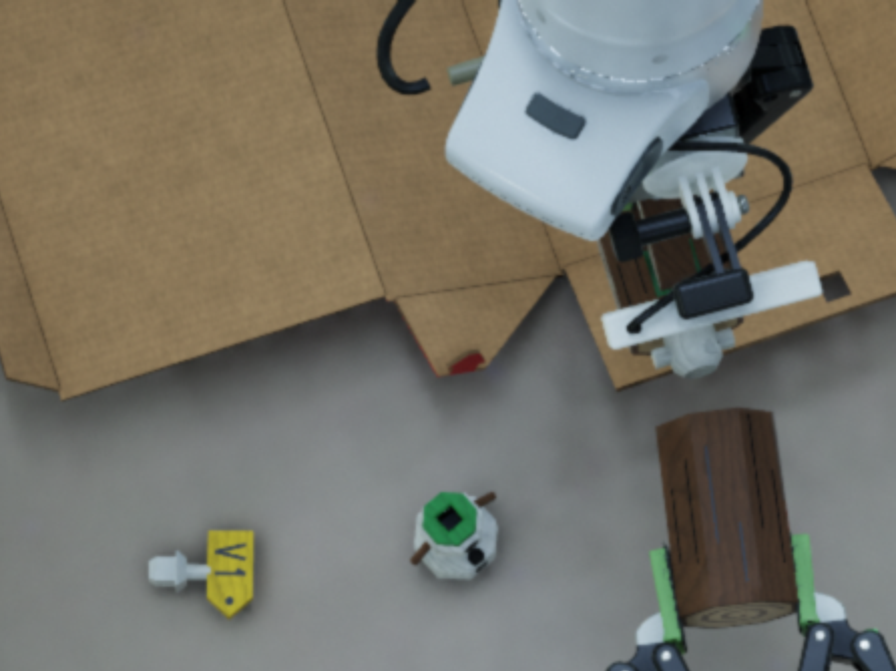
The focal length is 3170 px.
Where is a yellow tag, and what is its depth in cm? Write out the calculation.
Location: (224, 547)
Edge pixels: (149, 574), (253, 574)
Apparent span = 253 - 149 = 104 px
Actual span ≈ 5.0 cm
Distance from the camera = focal length × actual span / apparent span = 3170 × 5.0 / 104 = 152.4 cm
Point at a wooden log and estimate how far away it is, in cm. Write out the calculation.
Location: (736, 587)
Edge pixels: (713, 409), (740, 626)
Apparent span = √((740 - 713)² + (626 - 409)²) = 219 px
Actual span ≈ 9.3 cm
Distance from the camera = focal length × actual span / apparent span = 3170 × 9.3 / 219 = 134.6 cm
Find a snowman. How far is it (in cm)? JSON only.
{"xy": [453, 537], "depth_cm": 149.4}
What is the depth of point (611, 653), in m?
1.528
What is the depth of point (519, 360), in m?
1.568
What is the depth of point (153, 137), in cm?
154.3
